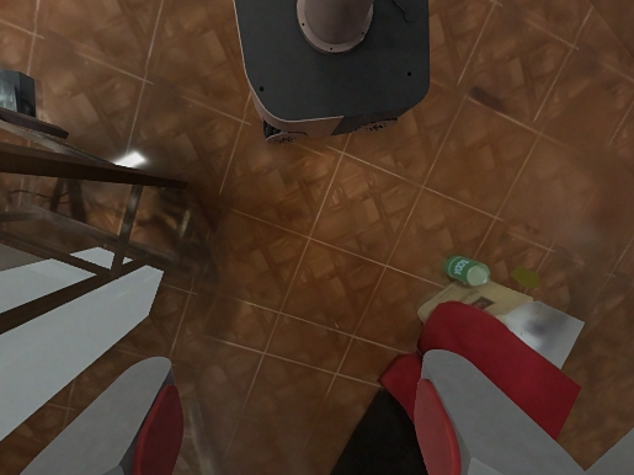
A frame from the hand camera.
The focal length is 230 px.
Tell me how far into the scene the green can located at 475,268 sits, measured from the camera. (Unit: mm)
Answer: 935 millimeters
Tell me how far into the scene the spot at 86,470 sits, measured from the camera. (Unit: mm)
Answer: 54 millimeters
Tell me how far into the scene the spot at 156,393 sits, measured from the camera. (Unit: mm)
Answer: 78 millimeters
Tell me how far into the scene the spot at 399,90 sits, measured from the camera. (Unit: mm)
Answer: 672 millimeters
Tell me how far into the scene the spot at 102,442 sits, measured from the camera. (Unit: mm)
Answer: 61 millimeters
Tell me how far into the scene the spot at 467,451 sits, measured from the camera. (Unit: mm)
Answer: 67 millimeters
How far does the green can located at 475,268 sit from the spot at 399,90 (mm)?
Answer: 697 millimeters
